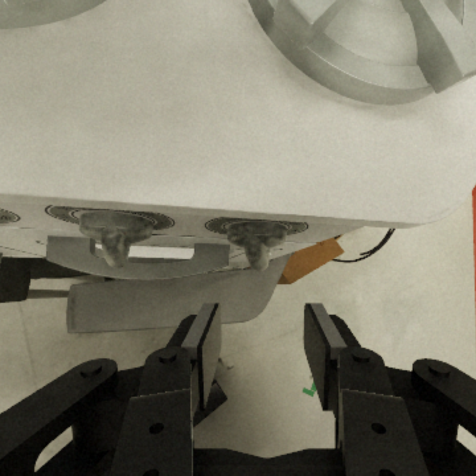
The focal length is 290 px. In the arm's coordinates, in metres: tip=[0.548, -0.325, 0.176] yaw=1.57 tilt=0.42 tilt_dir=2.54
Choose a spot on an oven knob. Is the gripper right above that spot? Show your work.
Oven knob: at (255, 245)
Where the gripper would land: (211, 302)
Gap right in the image: about 0.003 m
Gap up in the image: about 0.039 m
Image right, in the arm's axes = (cos(yaw), sin(yaw)) = (cos(1.57), sin(1.57)) = (0.001, 1.000)
Image up, in the arm's axes = (-sin(yaw), cos(yaw)) = (-1.000, 0.001)
Move = gap right * image right + gap up * image up = 0.003 * (0.001, 1.000) + 0.039 * (-1.000, 0.001) = (-0.039, 0.003) m
Goal = tip + move = (0.548, -0.325) + (-0.039, 0.003) = (0.509, -0.322) m
Length of the move = sqrt((-0.039)^2 + 0.003^2) = 0.039 m
Lined up (within 0.02 m)? 0.039 >= 0.02, so no
